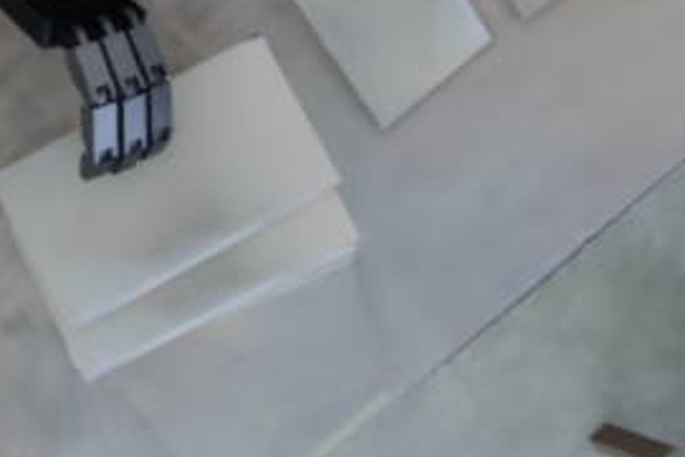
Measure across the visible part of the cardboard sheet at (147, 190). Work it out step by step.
Real size ≈ 30.9 cm
Opposite edges: (30, 254), (300, 107)
Size in the image = √((300 − 30)² + (254 − 107)²) = 307 px
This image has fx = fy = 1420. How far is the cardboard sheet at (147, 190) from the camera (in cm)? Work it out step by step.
Distance from the camera = focal length × real size / size in the image = 1420 × 30.9 / 307 = 142.9 cm
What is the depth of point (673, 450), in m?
2.294
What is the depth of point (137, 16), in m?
1.369
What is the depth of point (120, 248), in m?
1.426
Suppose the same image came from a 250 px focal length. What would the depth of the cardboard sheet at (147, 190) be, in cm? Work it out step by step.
Distance from the camera = focal length × real size / size in the image = 250 × 30.9 / 307 = 25.2 cm
